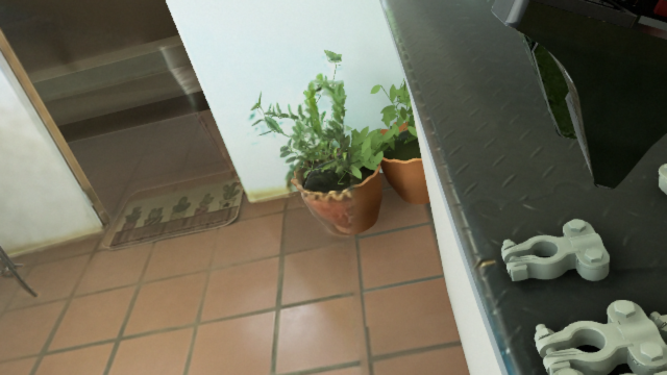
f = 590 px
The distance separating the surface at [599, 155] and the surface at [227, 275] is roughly 190.0cm.
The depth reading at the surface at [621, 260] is 38.5cm.
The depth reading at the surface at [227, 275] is 209.1cm.
